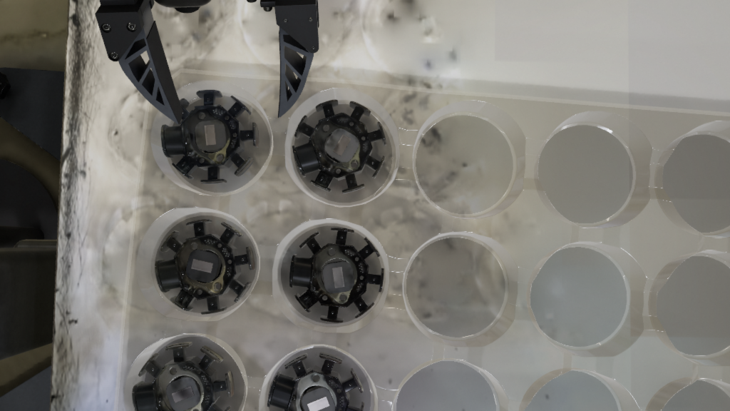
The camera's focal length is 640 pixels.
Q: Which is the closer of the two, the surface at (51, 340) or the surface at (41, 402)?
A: The surface at (51, 340)
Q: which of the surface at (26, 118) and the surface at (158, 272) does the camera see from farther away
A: The surface at (26, 118)
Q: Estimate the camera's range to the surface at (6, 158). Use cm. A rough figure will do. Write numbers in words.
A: One hundred forty-two centimetres
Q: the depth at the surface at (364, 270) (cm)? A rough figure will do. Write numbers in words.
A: Fifty-seven centimetres
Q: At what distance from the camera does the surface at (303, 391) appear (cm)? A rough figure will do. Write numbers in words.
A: Fifty-seven centimetres
